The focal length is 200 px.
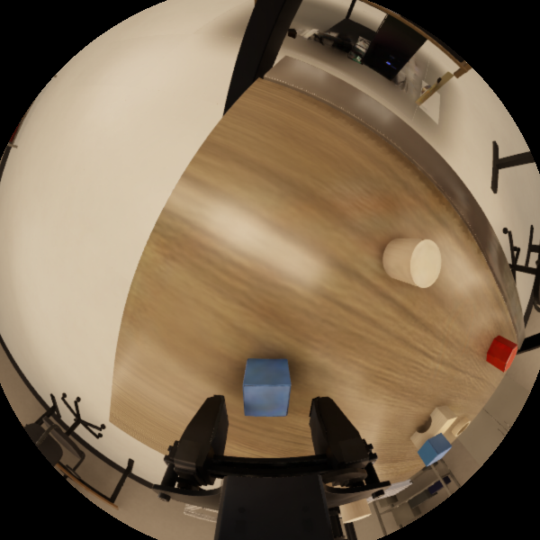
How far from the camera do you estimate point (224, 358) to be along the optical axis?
129mm

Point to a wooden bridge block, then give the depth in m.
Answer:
(442, 411), 0.138 m

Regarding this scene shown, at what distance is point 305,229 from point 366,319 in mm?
76

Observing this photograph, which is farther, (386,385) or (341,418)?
(386,385)

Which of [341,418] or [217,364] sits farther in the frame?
[217,364]

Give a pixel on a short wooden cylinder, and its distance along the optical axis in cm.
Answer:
[410,268], 9.1 cm

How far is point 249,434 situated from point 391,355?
147mm

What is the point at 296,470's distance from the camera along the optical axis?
0.181ft

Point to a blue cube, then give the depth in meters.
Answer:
[275, 380], 0.105 meters

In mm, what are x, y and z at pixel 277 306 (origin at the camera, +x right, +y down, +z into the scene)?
(5, 23, 124)

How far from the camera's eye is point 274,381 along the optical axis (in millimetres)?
104

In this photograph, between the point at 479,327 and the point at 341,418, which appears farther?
the point at 479,327

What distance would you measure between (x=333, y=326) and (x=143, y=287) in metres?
0.135

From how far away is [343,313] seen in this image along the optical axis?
4.94 inches

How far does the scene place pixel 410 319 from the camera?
12.8cm

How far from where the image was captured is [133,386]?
134 mm

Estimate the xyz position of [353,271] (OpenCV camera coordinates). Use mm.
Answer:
(54, 1, 121)

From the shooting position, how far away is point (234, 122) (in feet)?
0.347

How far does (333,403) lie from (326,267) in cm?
8.2

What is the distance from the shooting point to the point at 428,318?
12.9cm
